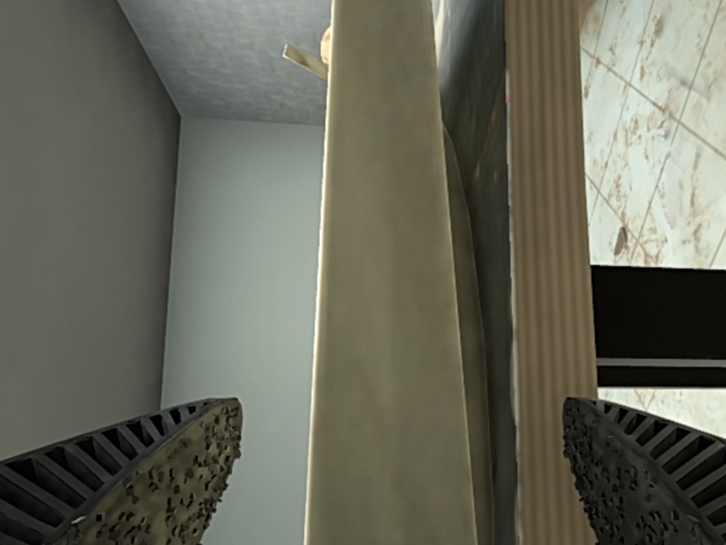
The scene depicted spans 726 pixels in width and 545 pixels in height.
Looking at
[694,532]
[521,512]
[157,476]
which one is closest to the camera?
[694,532]

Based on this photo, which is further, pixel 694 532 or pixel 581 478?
pixel 581 478

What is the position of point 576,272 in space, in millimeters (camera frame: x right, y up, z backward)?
(55, 0, -150)

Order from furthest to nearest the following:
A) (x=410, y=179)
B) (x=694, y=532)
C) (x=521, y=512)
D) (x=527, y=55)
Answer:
(x=527, y=55)
(x=521, y=512)
(x=410, y=179)
(x=694, y=532)

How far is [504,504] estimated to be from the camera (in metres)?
0.14

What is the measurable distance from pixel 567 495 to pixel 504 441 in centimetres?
2.1

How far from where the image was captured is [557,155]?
15.8 cm

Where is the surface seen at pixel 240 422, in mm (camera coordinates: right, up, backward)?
(-21, -26, -105)

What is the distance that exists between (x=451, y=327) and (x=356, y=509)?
0.03m

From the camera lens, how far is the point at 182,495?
88 millimetres

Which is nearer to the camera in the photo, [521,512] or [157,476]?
[157,476]

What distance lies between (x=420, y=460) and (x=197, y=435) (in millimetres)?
34

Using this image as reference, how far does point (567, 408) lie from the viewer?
0.315 ft

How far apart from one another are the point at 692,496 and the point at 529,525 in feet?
0.25

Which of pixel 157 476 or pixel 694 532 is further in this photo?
pixel 157 476

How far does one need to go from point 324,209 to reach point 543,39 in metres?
0.10

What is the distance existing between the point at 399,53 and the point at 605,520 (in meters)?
0.10

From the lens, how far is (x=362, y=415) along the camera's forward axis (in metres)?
0.08

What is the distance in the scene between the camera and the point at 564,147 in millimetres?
159

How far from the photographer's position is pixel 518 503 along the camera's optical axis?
0.13 m

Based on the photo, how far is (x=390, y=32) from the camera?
13.3cm

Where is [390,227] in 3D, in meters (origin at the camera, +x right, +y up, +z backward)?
(0.005, 0.007, -0.103)

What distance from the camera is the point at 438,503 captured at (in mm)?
77
